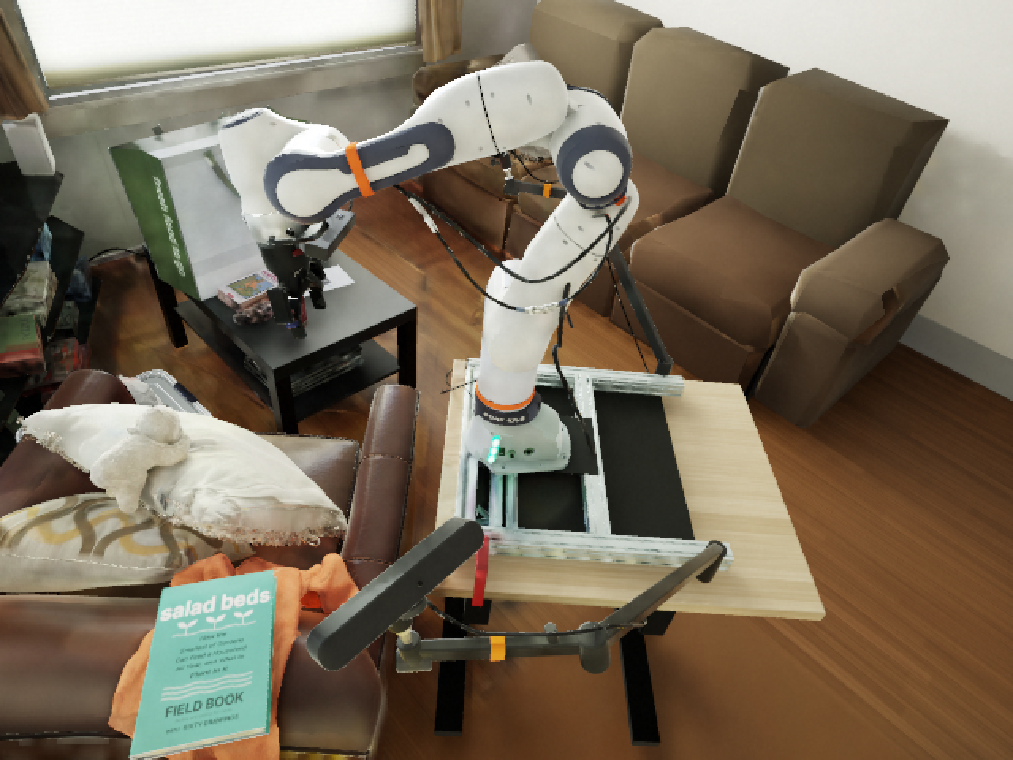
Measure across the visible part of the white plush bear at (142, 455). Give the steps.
Physical span ≈ 17.5 cm
Edges: (106, 493), (179, 418)
Apparent span = √((179 − 106)² + (493 − 418)²) = 105 px
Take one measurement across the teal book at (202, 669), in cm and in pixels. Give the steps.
Physical span ≈ 23.4 cm
Edges: (199, 748), (207, 581)
Apparent span = √((207 − 199)² + (748 − 581)²) = 167 px
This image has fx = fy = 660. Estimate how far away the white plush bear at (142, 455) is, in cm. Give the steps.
Distance = focal length × physical span ÷ apparent span = 660 × 17.5 ÷ 105 = 110.0 cm
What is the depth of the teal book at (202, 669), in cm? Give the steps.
Distance = focal length × physical span ÷ apparent span = 660 × 23.4 ÷ 167 = 92.5 cm
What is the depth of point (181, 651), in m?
0.905
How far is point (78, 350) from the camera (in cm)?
244.8
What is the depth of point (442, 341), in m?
2.859
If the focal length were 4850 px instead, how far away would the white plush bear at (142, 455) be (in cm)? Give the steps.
Distance = focal length × physical span ÷ apparent span = 4850 × 17.5 ÷ 105 = 808.3 cm
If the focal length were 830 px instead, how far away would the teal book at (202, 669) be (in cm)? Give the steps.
Distance = focal length × physical span ÷ apparent span = 830 × 23.4 ÷ 167 = 116.3 cm
